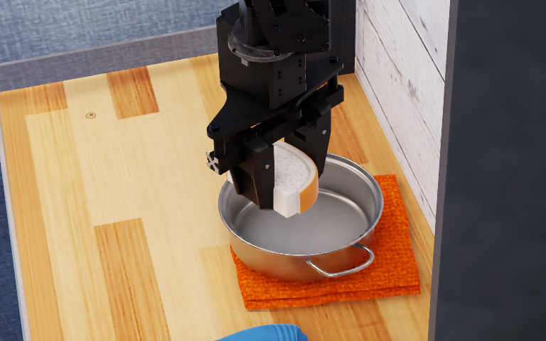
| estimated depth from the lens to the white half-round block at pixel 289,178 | 0.832 m |
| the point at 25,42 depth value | 1.047 m |
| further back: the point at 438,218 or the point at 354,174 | the point at 354,174 |
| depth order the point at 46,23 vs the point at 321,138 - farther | the point at 46,23 |
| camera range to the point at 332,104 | 0.847 m |
